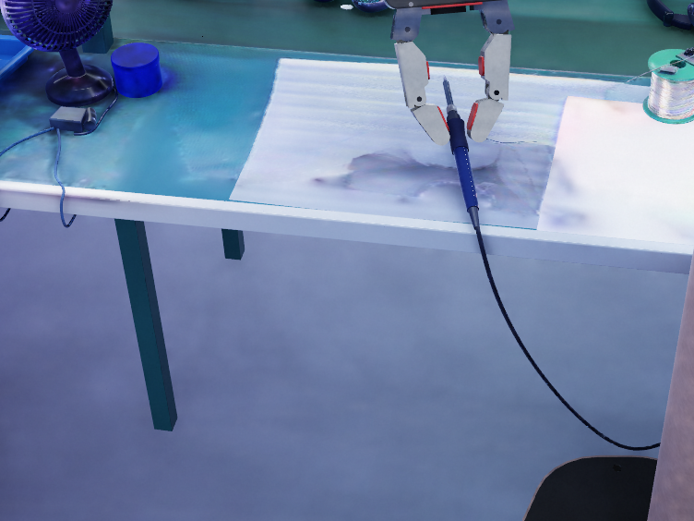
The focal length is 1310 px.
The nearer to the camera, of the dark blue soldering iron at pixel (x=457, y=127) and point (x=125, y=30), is the dark blue soldering iron at pixel (x=457, y=127).
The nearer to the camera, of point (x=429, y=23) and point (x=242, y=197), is point (x=242, y=197).
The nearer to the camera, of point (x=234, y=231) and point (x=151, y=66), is point (x=151, y=66).
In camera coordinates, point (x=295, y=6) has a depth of 5.9 ft.
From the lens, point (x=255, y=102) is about 5.3 ft away.
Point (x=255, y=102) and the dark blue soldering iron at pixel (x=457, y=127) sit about 0.9 ft from each other.
